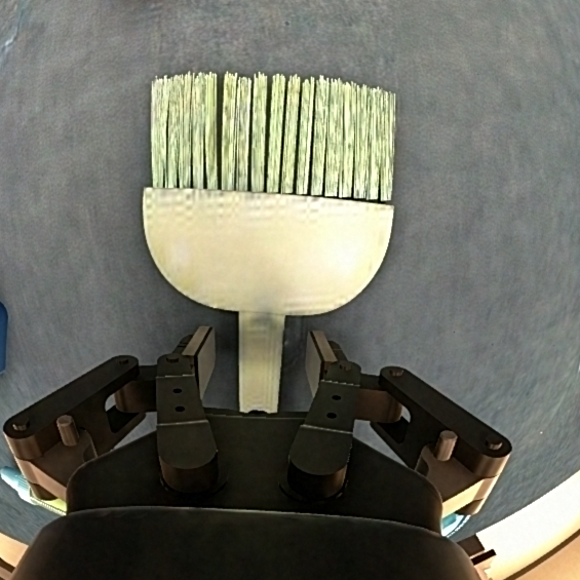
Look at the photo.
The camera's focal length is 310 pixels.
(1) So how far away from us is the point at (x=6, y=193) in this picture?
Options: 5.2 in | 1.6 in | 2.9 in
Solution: 5.2 in
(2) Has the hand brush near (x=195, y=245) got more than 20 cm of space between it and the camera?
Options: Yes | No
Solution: No
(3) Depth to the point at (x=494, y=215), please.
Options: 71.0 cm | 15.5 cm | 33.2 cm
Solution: 15.5 cm
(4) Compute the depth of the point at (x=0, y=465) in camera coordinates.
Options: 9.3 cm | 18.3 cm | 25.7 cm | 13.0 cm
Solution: 18.3 cm
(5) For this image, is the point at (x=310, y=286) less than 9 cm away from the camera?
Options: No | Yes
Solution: No
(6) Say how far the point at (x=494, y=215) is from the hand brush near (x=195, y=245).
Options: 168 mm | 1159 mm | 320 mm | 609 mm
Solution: 168 mm
